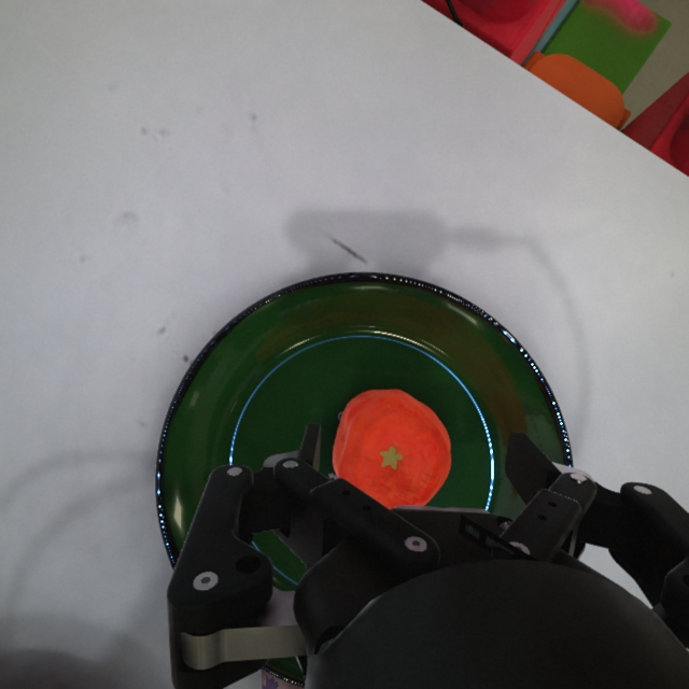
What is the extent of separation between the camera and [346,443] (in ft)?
0.700

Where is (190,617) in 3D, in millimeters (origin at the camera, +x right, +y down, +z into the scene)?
(-33, 59, 90)

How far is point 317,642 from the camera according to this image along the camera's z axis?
86 millimetres

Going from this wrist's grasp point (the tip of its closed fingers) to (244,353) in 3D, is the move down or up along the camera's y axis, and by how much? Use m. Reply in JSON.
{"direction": "up", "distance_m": 0.040}

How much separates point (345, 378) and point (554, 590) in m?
0.191

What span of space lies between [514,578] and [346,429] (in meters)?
0.159

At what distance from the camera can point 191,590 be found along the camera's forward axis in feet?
0.303

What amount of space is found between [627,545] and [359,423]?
0.377 ft

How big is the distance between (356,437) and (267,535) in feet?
0.317

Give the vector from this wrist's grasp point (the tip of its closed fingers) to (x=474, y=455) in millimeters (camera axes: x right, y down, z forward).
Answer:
(45, 22, 44)

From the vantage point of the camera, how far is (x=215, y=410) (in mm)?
244

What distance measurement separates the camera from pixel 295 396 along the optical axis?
10.00 inches

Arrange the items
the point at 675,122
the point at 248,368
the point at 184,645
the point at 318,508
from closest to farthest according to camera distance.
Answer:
1. the point at 184,645
2. the point at 318,508
3. the point at 248,368
4. the point at 675,122

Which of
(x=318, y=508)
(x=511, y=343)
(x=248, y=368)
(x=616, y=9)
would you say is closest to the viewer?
(x=318, y=508)

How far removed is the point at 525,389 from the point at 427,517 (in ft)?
0.434

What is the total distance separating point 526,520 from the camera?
116 millimetres

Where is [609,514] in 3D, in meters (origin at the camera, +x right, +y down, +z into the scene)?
(0.089, 0.057, 0.139)

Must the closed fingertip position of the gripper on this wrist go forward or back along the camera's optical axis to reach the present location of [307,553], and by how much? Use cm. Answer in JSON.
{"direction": "back", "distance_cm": 7.3}

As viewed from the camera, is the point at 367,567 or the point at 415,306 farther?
the point at 415,306

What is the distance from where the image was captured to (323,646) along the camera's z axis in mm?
85

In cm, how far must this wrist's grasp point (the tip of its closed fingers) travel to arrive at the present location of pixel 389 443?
1.2

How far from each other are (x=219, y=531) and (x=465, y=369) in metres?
0.177

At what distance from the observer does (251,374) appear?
25.1 cm

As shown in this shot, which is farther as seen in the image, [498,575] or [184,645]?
[184,645]

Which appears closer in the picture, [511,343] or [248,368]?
[511,343]

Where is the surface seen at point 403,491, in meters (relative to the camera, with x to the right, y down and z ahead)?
(0.028, 0.070, 0.199)

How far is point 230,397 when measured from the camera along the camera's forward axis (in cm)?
24.8
